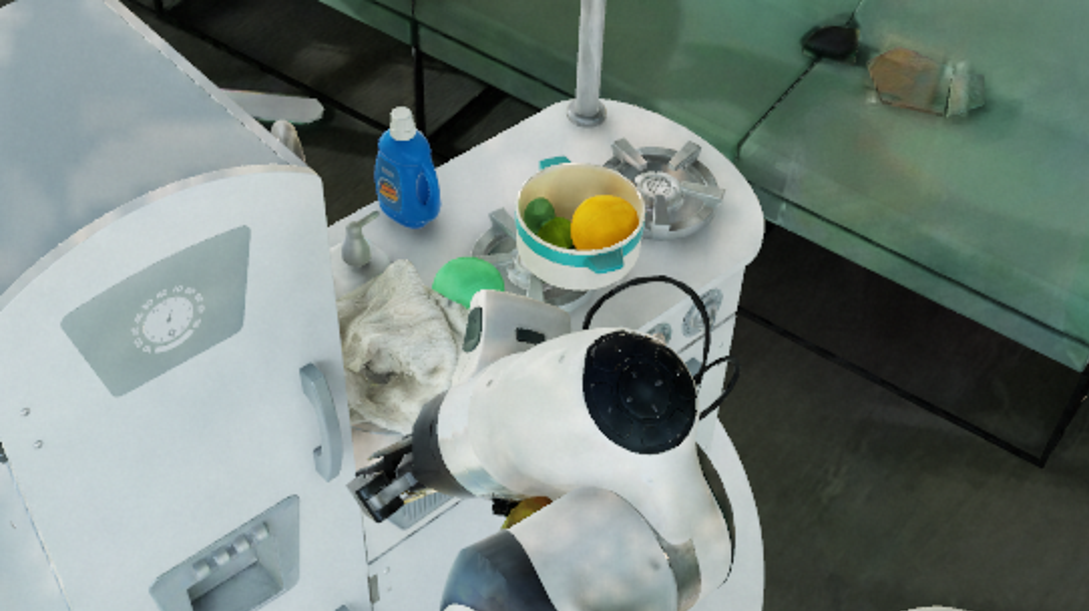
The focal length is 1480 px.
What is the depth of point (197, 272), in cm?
95.4
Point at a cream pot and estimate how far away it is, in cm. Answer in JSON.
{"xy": [583, 181], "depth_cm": 146.8}
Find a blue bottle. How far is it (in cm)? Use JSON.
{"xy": [414, 189], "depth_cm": 145.4}
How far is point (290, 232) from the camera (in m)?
0.992
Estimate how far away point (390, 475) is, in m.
1.024
